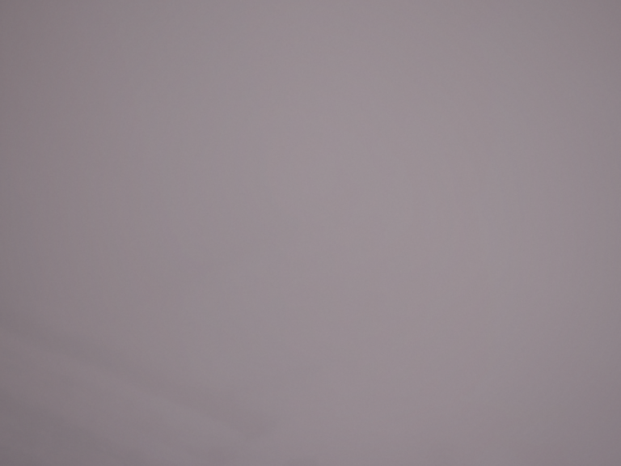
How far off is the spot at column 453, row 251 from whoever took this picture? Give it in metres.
0.455 m
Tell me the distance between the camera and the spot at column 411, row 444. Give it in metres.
0.517 m
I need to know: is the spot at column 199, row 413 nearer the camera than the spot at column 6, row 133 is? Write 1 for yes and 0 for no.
0
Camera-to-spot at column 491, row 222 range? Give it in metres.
0.445 m
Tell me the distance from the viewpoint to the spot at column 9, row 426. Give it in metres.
0.547 m
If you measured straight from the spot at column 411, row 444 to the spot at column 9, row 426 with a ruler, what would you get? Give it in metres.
0.210 m
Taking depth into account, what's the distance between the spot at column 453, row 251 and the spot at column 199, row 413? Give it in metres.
0.160 m
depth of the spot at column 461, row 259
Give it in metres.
0.457 m
